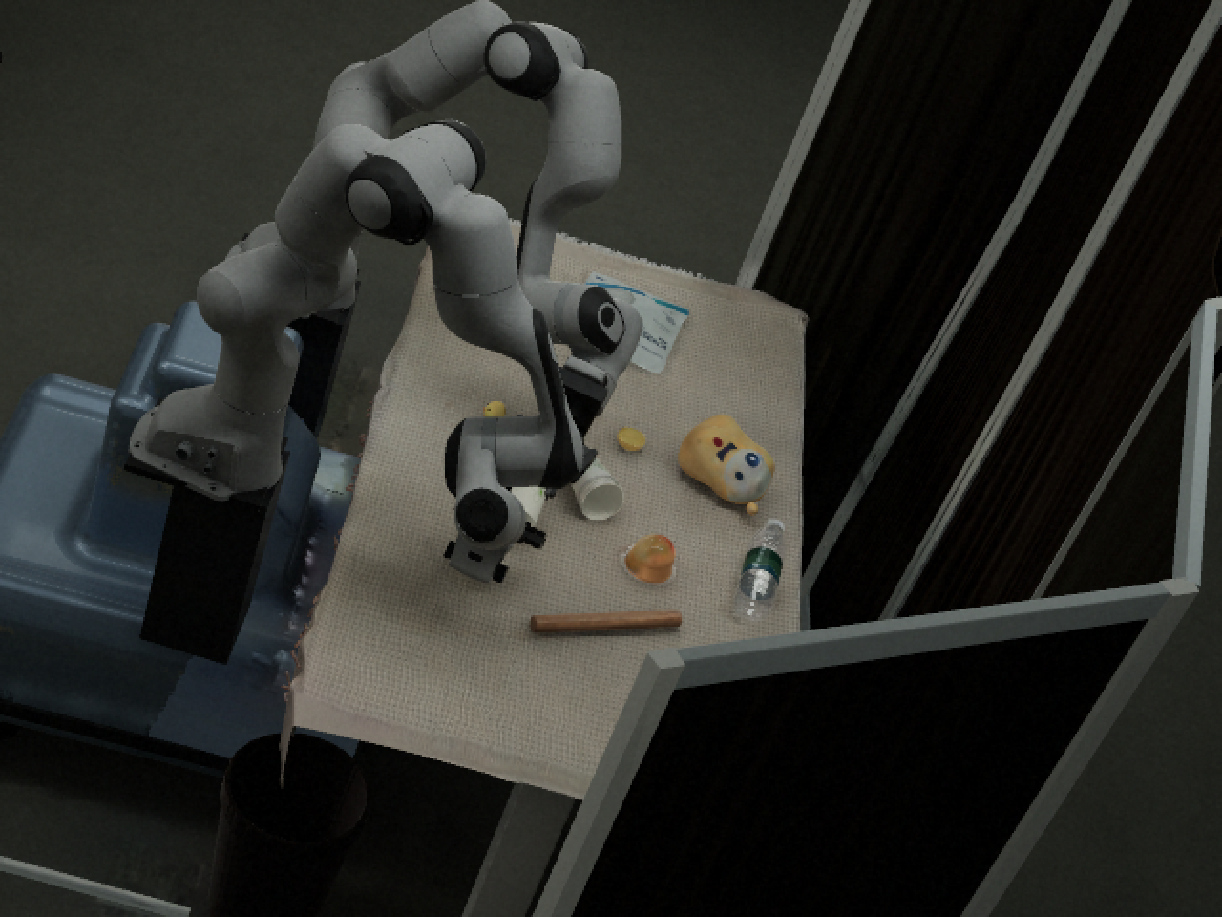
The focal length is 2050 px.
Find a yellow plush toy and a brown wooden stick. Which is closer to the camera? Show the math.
Yellow plush toy: pixel (699, 457), depth ≈ 330.4 cm
Brown wooden stick: pixel (587, 621), depth ≈ 298.4 cm
Compare the depths: 298.4 < 330.4
Closer to the camera: brown wooden stick
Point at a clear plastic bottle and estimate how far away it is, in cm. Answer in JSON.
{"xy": [758, 553], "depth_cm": 317.0}
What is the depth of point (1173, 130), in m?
2.988
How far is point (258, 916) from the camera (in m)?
3.225
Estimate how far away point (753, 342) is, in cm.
373.9
